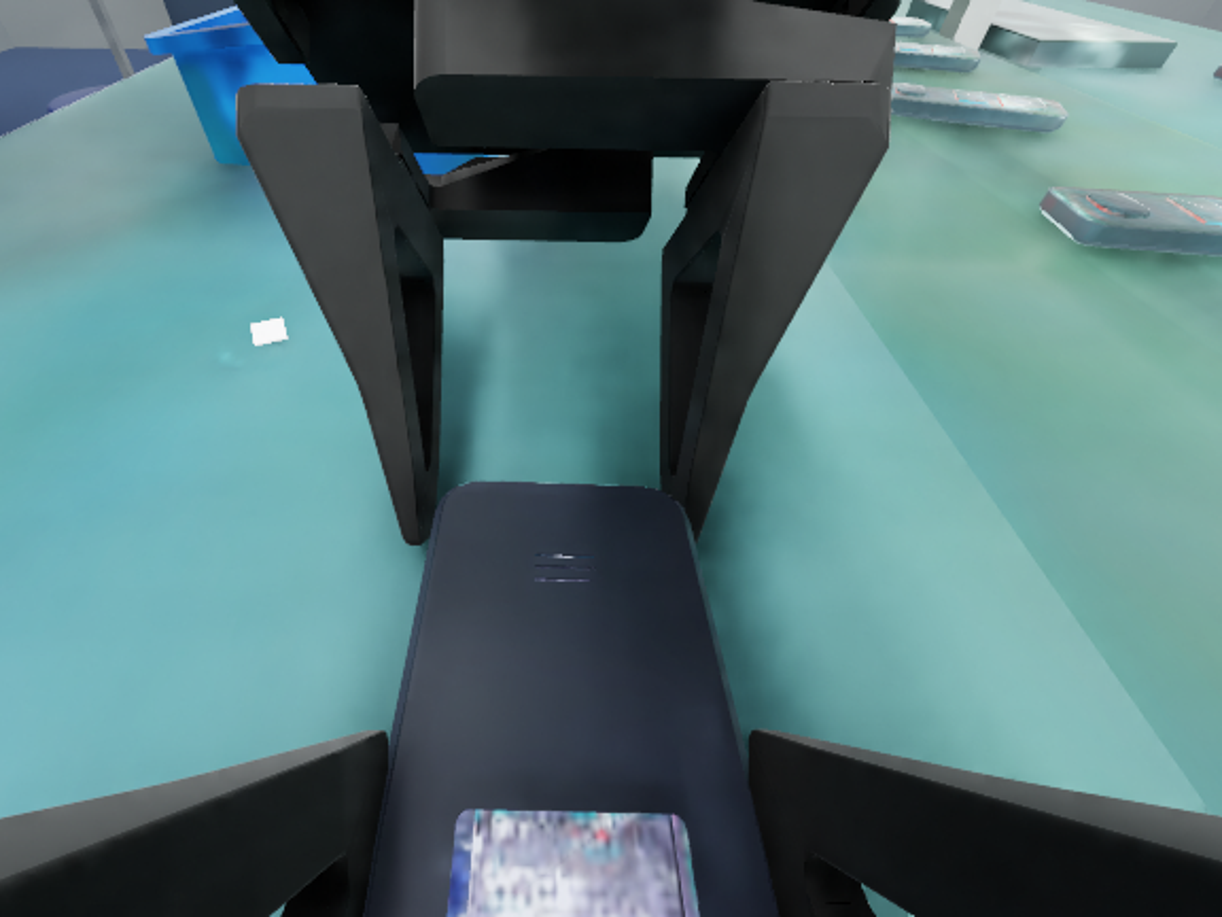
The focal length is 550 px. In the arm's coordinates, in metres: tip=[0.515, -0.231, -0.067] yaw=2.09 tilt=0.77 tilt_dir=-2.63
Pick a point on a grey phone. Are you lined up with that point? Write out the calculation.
Grey phone: pixel (1112, 213)
Going straight down, the gripper lands at: (564, 801)
Gap right in the picture ≈ 0.257 m
Gap up in the picture ≈ 0.233 m
Picture right, in the arm's axes = (cos(yaw), sin(yaw)) = (cos(2.09), sin(2.09)) = (-0.496, 0.868)
Picture up, in the arm's axes = (-sin(yaw), cos(yaw)) = (-0.868, -0.496)
Move = gap right · picture right + gap up · picture up = 0.257 · (-0.496, 0.868) + 0.233 · (-0.868, -0.496) = (-0.330, 0.108) m
Goal = tip + move = (0.515, -0.231) + (-0.330, 0.108) = (0.185, -0.123) m
Distance to move = √((-0.330)² + 0.108²) = 0.347 m
Lined up (within 0.02 m)? 0.347 ≥ 0.02, so no
